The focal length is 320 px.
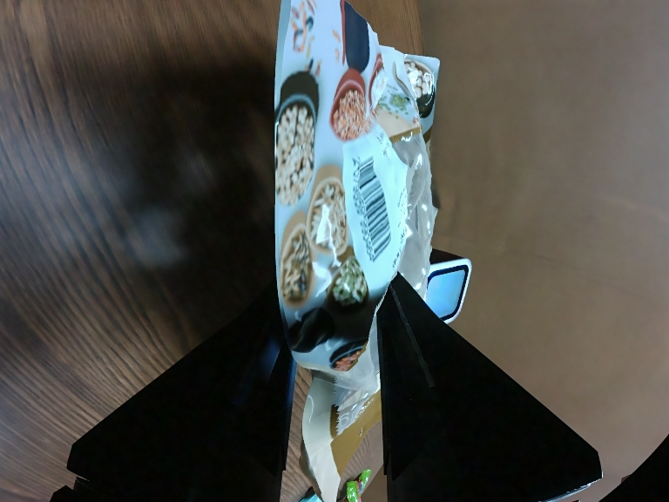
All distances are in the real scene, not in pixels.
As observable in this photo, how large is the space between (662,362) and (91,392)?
0.727 meters

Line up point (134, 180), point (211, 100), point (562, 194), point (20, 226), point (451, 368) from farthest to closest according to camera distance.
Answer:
point (562, 194) > point (211, 100) > point (134, 180) > point (20, 226) > point (451, 368)

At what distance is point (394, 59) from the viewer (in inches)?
4.18

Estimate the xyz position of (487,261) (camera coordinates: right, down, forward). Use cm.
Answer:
(24.2, 1.7, 46.0)

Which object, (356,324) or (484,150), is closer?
(356,324)

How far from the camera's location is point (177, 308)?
162 mm

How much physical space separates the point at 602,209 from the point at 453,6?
30.5cm

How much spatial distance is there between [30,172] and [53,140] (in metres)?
0.016

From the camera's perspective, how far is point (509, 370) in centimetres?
57.2

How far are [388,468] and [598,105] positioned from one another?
387mm

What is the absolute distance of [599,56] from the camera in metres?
0.202

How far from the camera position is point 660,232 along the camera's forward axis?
0.244 m

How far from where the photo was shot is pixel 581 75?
0.229 meters

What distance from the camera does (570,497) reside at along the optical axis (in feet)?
1.810

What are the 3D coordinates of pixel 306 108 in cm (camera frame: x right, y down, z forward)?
(-0.4, -2.0, 4.2)

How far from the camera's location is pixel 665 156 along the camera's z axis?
0.661 ft

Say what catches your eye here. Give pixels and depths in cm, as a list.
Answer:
- beige dried food bag (344,228): 6.2 cm

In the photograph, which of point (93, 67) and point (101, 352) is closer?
point (93, 67)
